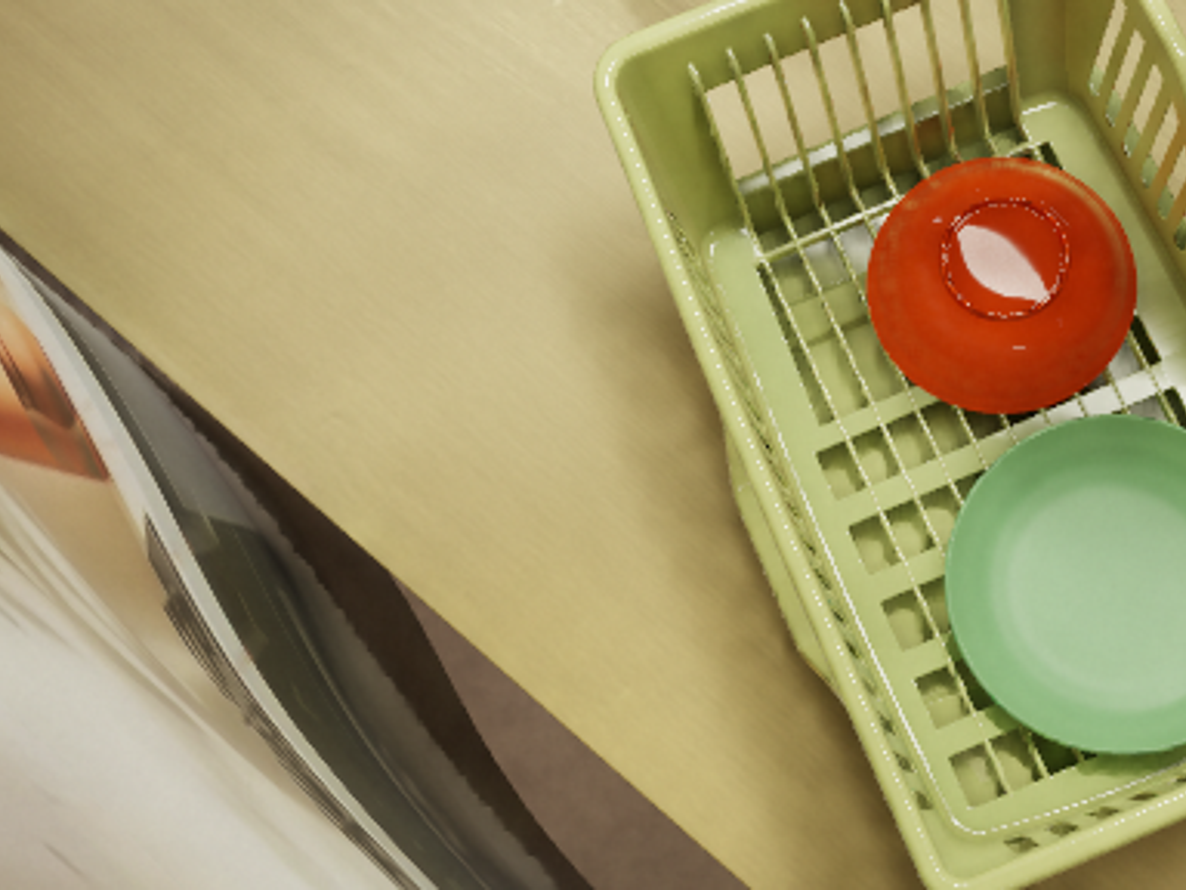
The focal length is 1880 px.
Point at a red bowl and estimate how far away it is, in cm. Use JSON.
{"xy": [986, 258], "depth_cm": 100.3}
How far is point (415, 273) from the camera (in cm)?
113.9
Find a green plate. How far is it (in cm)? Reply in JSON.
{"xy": [1128, 520], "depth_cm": 100.6}
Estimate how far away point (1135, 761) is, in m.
0.98
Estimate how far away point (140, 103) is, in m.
1.18
